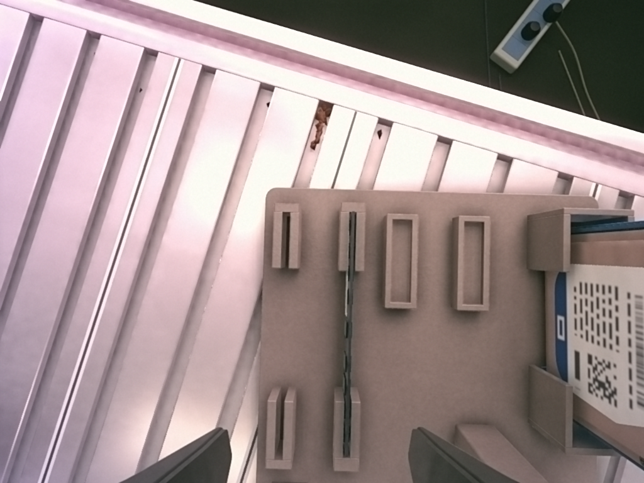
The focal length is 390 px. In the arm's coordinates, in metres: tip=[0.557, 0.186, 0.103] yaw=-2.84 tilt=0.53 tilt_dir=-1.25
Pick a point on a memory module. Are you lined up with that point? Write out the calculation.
Memory module: pixel (346, 373)
Spot straight below the gripper: (324, 328)
Offset right in the image ≈ 0.012 m
Offset up in the image ≈ -0.021 m
Image right, in the arm's axes = (cos(yaw), sin(yaw)) = (cos(-2.84), sin(-2.84)) = (-0.955, -0.297)
Image up, in the arm's axes = (-sin(yaw), cos(yaw)) = (0.297, -0.955)
Move = offset right × image right + offset up × image up = 0.012 × (-0.955, -0.297) + (-0.021) × (0.297, -0.955) = (-0.018, 0.016) m
New position = tip + move = (0.557, 0.186) + (-0.018, 0.016) = (0.539, 0.202) m
Distance to move = √((-0.018)² + 0.016²) = 0.024 m
Lined up (within 0.02 m)? 0.024 ≥ 0.02, so no
